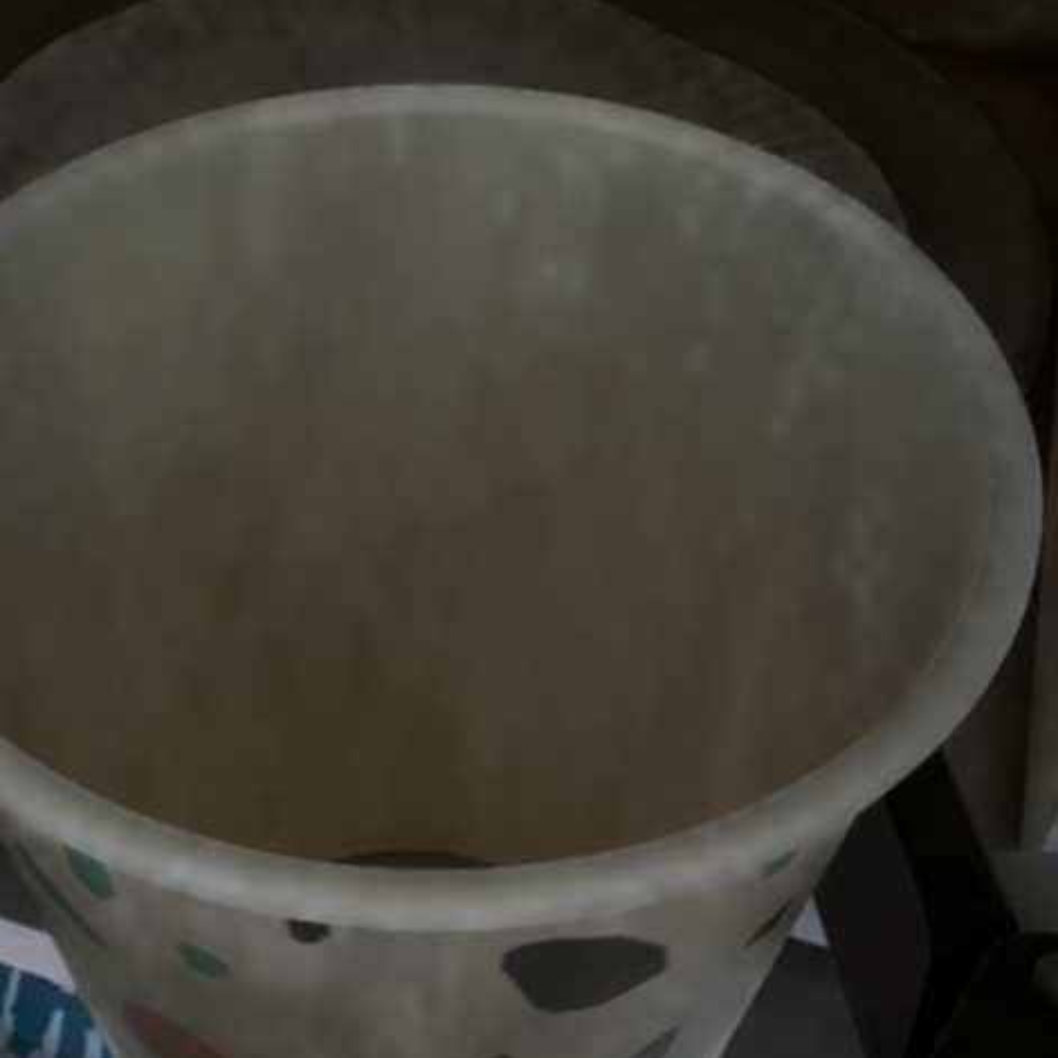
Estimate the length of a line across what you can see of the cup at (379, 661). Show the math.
Actual size ≈ 8.4 cm
Edge pixels: (20, 877), (971, 305)
Size in the image = √((971 - 20)² + (877 - 305)²) = 1110 px
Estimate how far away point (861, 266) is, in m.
0.137
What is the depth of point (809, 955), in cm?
31.6
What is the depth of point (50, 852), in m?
0.111
